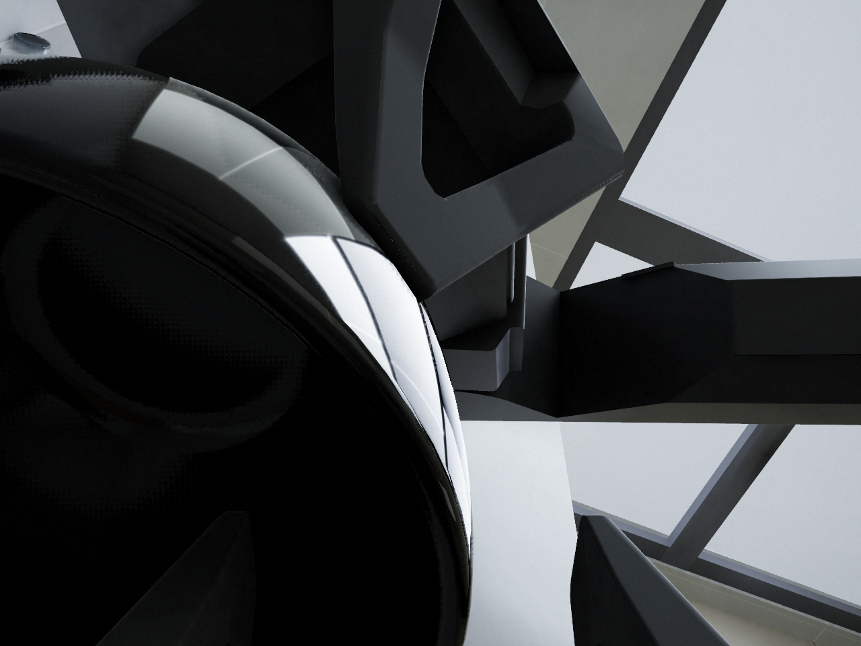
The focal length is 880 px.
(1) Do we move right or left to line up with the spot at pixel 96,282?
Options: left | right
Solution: left
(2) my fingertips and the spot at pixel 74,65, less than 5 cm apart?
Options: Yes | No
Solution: No
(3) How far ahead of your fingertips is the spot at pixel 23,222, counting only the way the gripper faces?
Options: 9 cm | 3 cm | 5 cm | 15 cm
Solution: 5 cm
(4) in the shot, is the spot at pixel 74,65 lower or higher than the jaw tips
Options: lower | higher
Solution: higher
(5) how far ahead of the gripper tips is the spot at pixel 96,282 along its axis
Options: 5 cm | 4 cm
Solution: 5 cm
